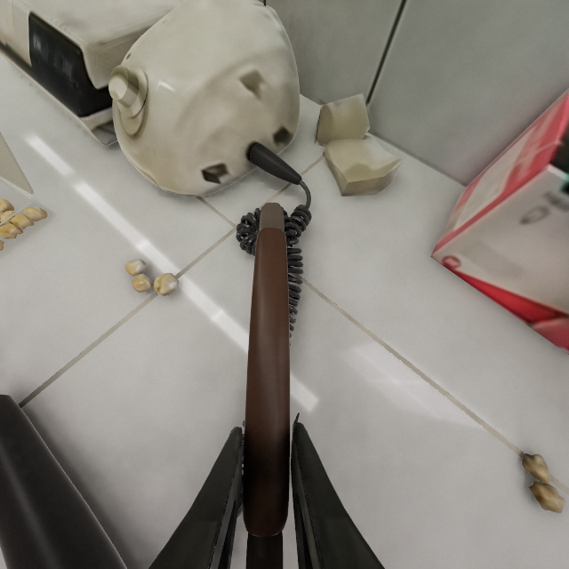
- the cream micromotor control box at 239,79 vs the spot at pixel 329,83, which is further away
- The spot at pixel 329,83
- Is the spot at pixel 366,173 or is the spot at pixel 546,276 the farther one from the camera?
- The spot at pixel 366,173
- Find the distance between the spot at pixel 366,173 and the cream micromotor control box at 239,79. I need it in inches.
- Around 4.7 inches
